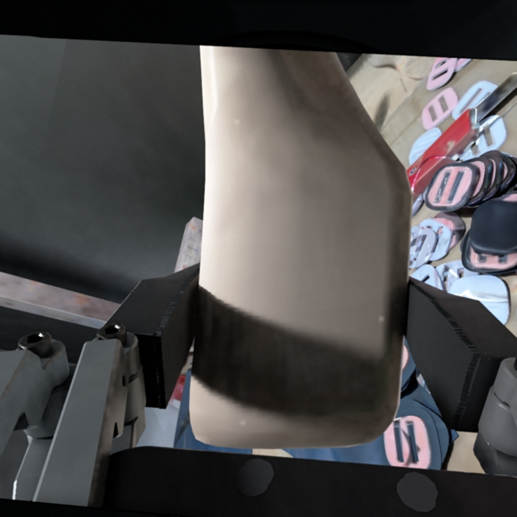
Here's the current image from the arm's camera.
How far are the fingers' ends from the pink buckle at pixel (438, 71)? Answer in millimeters. 411
Is 100 mm more than the distance from the fingertips to the red utility knife at pixel (461, 136)? No.
The buckle at pixel (452, 180) on the left side of the tool? No.
how far ahead along the gripper direction is the buckle at pixel (452, 180)
Answer in millimeters. 206
How far away from the fingertips is the black rimmed pink buckle at pixel (480, 193)? Answer in millimeters. 235
